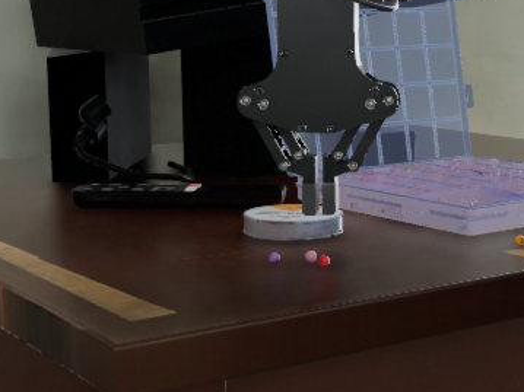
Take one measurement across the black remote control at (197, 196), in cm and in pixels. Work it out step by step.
Real size ≈ 16.0 cm
Opposite edges: (71, 195), (284, 197)
Size in the image = √((284 − 71)² + (197 − 195)²) = 213 px
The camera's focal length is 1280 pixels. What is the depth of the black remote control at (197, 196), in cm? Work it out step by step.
Depth = focal length × real size ÷ size in the image = 1280 × 16.0 ÷ 213 = 96.2 cm
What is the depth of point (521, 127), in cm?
164.3
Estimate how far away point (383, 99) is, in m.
0.71
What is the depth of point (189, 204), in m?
0.95
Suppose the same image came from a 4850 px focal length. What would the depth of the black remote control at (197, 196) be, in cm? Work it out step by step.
Depth = focal length × real size ÷ size in the image = 4850 × 16.0 ÷ 213 = 364.3 cm
